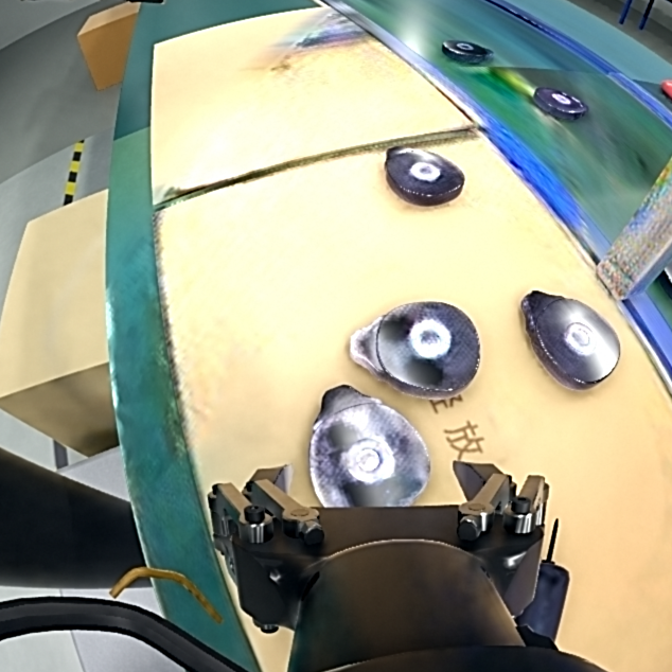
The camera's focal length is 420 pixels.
sideways move to the surface at <3, 453>	Left: 31.8 centimetres
finger alignment to the surface at <204, 411>	Left: 11.0 centimetres / up: 2.3 centimetres
left or right from the jaws to the surface at <376, 160>	Right
the surface at <376, 160> vertical misalignment, end effector frame	Up: 24.9 centimetres
fingers-to-surface at <3, 453> vertical offset, gripper frame	Down: 1.7 centimetres
